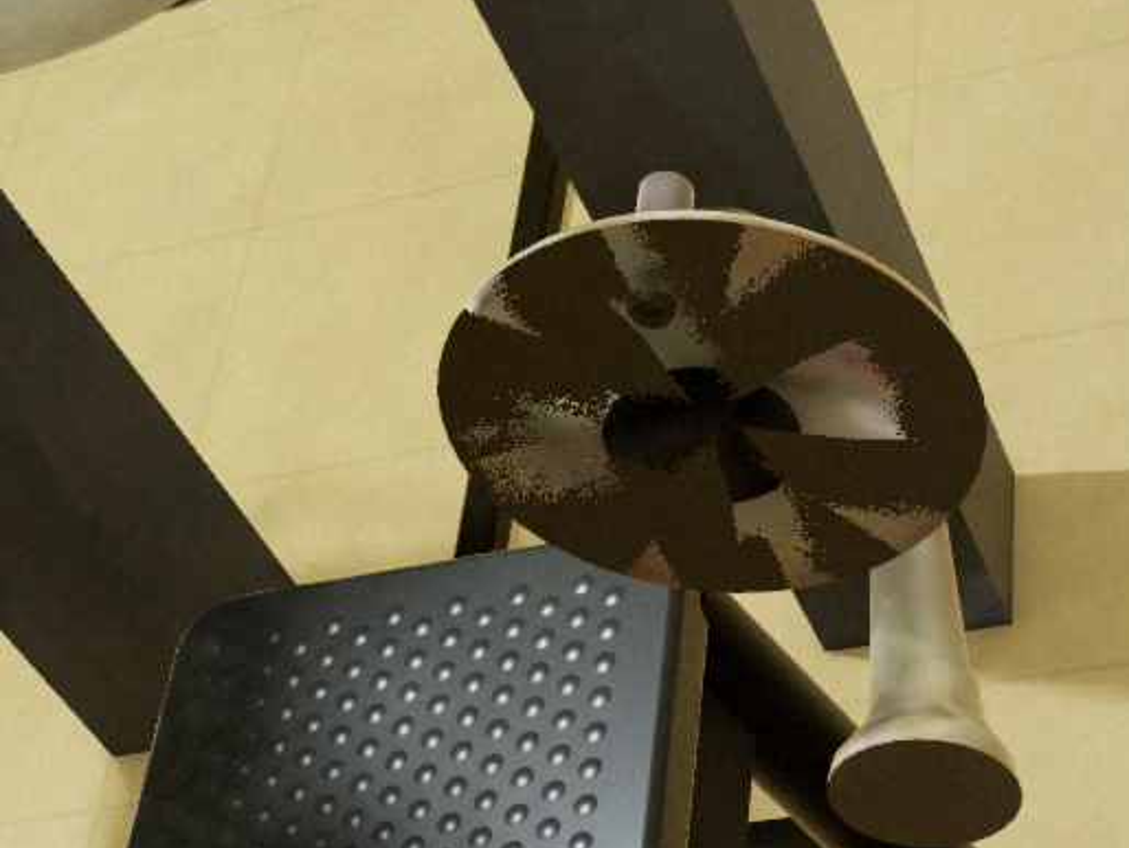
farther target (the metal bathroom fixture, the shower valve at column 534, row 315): the metal bathroom fixture
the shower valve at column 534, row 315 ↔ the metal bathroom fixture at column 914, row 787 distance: 9.3 inches
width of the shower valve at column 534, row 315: 5.8 inches
